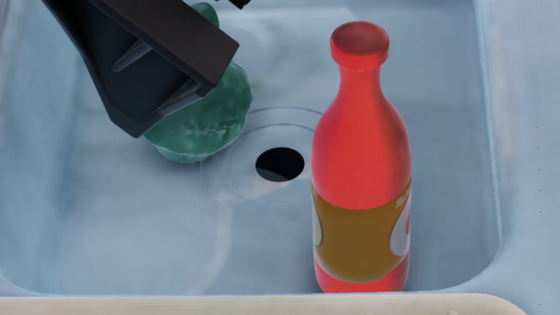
Input: What's the camera depth reading for the red bottle located at (359, 212)?
Output: 538 millimeters.
Input: Which is nearer to us in this shot, the spot at (226, 50) or the spot at (420, 150)?
Output: The spot at (226, 50).
Input: So how much further back is the spot at (152, 218) than the spot at (201, 308), then?
Output: 112 millimeters.
